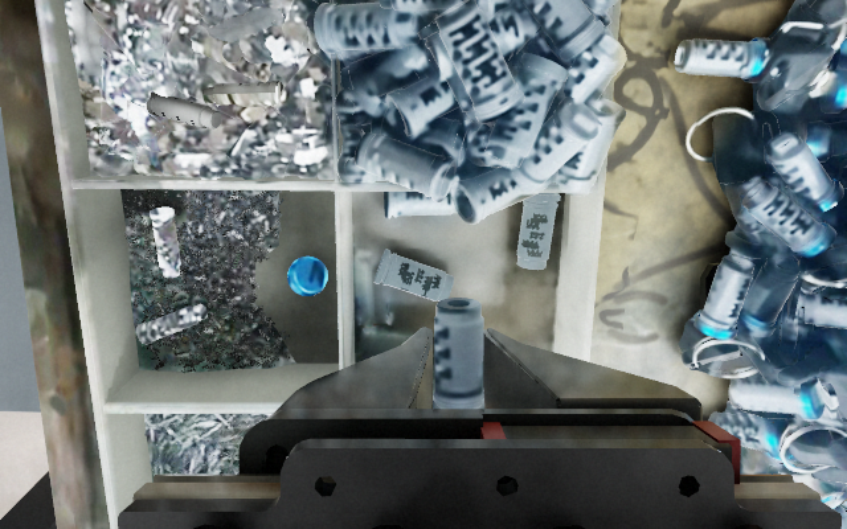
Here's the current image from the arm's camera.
Input: I'm curious how long the cylinder @ [729, 299] is. I need it in millimetres.
Output: 33
Input: I want to know how far the cylinder @ [729, 299] is from the camera. I need it in millimetres.
Output: 234
